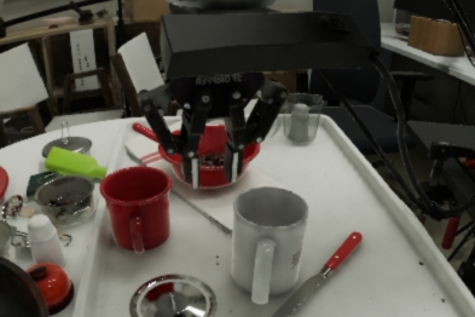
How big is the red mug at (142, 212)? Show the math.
Real size: about 11.6 cm
Edges: (129, 166), (154, 249)
Size in pixels = sqrt((154 - 129)^2 + (249 - 166)^2) = 87 px
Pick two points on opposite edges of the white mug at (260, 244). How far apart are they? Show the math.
Real size: about 7.7 cm
Edges: (232, 243), (303, 246)
Size in pixels = sqrt((303 - 232)^2 + (246 - 243)^2) = 71 px
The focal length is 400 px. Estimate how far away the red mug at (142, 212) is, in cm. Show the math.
Distance = focal length * real size / size in pixels = 400 * 11.6 / 87 = 53.3 cm
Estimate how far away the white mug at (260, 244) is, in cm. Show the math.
Distance = focal length * real size / size in pixels = 400 * 7.7 / 71 = 43.4 cm
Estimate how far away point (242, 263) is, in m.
0.435
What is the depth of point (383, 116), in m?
1.899
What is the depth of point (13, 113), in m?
1.347
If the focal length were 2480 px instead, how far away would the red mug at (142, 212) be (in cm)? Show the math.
Distance = focal length * real size / size in pixels = 2480 * 11.6 / 87 = 330.7 cm
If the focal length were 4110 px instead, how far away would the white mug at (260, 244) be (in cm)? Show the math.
Distance = focal length * real size / size in pixels = 4110 * 7.7 / 71 = 445.7 cm
